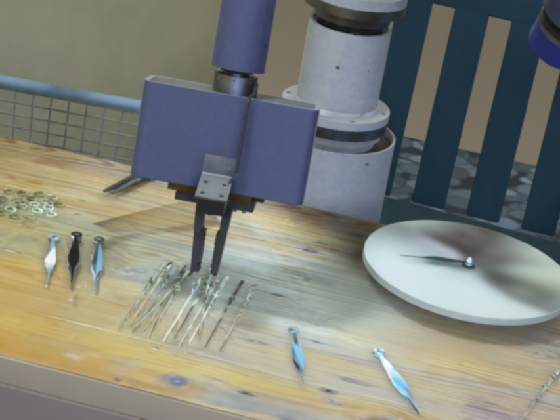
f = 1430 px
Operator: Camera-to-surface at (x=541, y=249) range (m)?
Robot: 2.46
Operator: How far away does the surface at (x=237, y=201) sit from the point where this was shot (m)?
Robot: 1.22
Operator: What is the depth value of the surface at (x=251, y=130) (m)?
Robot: 1.21
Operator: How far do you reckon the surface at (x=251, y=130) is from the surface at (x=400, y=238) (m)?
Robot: 0.27
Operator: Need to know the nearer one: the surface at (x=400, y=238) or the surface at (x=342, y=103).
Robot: surface at (x=400, y=238)
